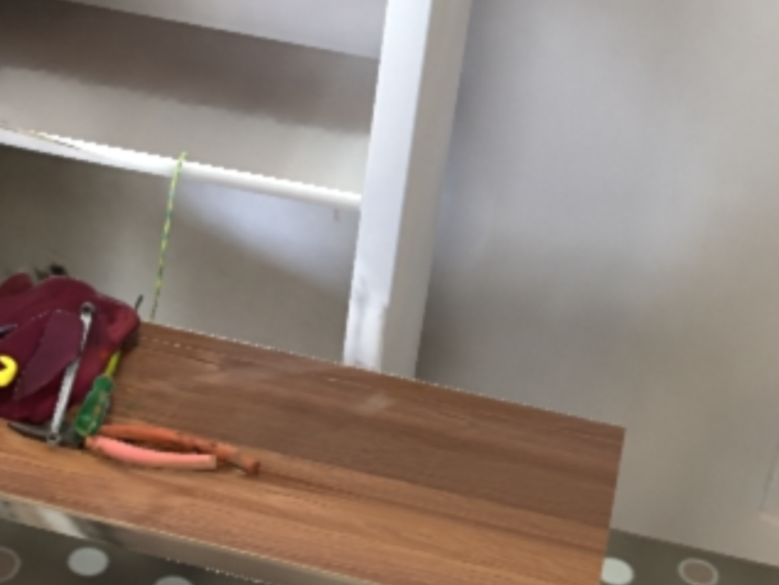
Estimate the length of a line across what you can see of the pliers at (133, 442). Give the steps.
Real size: about 23.5 cm
Edges: (61, 428), (257, 467)
Size in the image = sqrt((257 - 61)^2 + (467 - 428)^2) = 200 px
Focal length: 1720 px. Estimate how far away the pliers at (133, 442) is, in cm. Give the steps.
Depth = focal length * real size / size in the image = 1720 * 23.5 / 200 = 202.1 cm
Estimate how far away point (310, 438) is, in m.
2.037
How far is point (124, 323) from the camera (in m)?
2.126
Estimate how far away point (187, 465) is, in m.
1.965
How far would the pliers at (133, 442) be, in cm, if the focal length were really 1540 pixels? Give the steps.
Depth = focal length * real size / size in the image = 1540 * 23.5 / 200 = 180.9 cm
